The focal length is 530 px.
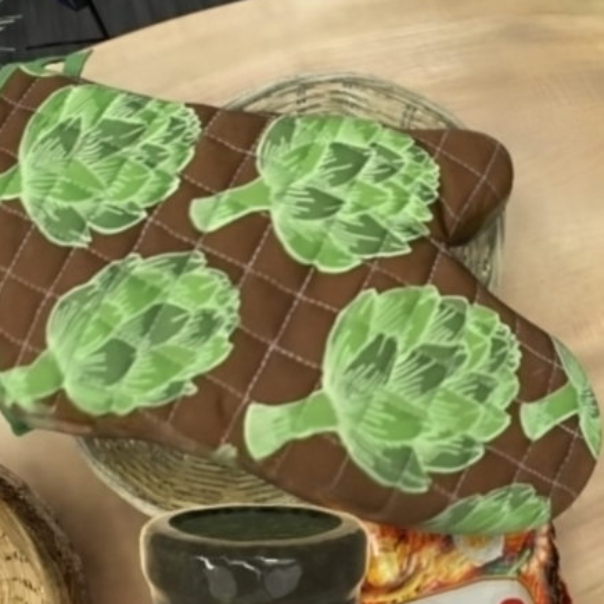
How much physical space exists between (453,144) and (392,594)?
7.91 inches

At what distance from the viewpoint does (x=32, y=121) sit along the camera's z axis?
0.663 ft

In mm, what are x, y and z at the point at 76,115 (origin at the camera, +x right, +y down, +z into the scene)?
(-94, -81, 204)

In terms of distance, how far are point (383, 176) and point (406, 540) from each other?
0.158 m

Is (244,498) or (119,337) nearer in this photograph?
(119,337)

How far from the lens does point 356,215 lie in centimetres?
20.5

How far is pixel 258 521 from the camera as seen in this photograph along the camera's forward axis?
112mm

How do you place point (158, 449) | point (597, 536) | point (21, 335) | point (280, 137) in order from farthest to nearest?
point (597, 536) → point (158, 449) → point (280, 137) → point (21, 335)

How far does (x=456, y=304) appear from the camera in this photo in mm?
198

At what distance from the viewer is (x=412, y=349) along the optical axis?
0.638ft

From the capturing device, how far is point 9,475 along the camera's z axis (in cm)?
20.6

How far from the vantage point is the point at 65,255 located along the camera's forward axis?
0.194 metres

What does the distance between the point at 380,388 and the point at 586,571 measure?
20.1 centimetres

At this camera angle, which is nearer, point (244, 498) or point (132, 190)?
point (132, 190)

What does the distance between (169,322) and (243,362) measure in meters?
0.031

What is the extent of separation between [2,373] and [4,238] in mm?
55

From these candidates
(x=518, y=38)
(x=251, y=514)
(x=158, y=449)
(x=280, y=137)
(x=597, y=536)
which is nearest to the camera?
(x=251, y=514)

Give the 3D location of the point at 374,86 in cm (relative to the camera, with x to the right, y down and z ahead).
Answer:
(3.6, -10.7, 24.9)

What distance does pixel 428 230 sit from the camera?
207mm

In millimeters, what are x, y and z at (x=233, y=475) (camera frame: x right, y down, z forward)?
(-32, 81, 239)

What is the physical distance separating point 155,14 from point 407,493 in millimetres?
1679

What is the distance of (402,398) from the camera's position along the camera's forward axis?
19.1 centimetres
